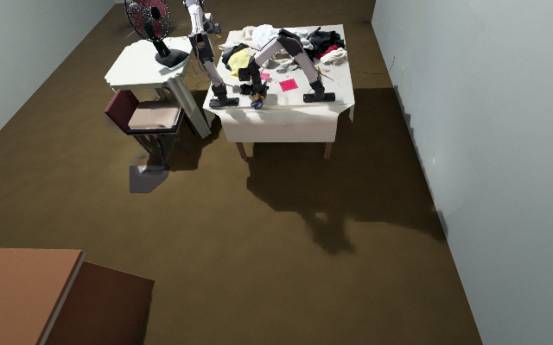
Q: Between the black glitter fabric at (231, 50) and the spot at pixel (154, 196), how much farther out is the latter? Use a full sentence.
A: From the camera, the spot at pixel (154, 196) is more distant than the black glitter fabric at (231, 50) by 0.41 meters.
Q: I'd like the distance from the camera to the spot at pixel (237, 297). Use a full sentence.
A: The photo places the spot at pixel (237, 297) at a depth of 1.59 meters.
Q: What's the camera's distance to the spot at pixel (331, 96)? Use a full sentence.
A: The camera is separated from the spot at pixel (331, 96) by 1.47 meters.
